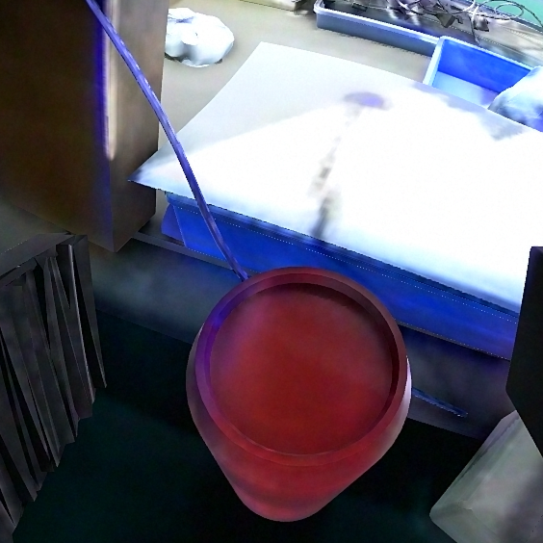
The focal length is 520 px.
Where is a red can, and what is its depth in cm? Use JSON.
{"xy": [271, 398], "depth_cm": 11.6}
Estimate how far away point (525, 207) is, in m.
0.259
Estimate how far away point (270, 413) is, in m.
0.114
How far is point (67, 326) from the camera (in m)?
0.073
